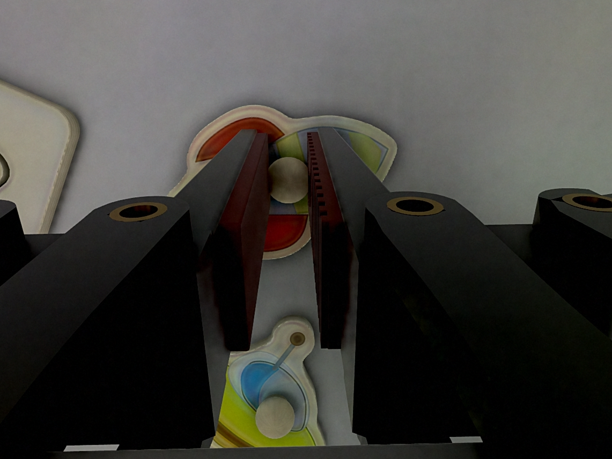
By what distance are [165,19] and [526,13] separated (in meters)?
0.105

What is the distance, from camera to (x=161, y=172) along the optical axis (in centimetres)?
13.5

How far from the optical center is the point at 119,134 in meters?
0.131

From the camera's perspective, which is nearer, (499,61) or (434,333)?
(434,333)

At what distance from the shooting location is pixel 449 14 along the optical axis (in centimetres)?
12.7

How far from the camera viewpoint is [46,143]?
12.4 cm

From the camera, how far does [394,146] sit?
0.129 meters

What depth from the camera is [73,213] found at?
13.6cm

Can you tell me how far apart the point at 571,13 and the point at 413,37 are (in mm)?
47

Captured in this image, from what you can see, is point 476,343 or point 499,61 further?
point 499,61

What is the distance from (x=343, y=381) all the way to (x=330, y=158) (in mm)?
97

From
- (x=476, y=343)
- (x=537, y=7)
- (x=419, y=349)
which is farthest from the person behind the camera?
(x=537, y=7)

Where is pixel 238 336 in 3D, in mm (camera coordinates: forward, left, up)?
(65, 10, -16)

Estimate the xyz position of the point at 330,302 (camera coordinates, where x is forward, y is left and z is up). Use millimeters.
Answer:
(64, -4, -11)

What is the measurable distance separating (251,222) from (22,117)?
0.091 metres

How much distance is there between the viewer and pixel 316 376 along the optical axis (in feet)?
0.511

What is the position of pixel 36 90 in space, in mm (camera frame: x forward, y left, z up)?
(127, 79, 41)

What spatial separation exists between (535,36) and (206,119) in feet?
0.330

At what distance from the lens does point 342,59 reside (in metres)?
0.129

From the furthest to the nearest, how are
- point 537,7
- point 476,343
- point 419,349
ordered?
point 537,7
point 419,349
point 476,343

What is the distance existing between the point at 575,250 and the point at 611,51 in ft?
0.403

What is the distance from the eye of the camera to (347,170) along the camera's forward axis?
0.262 feet

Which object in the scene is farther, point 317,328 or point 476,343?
point 317,328
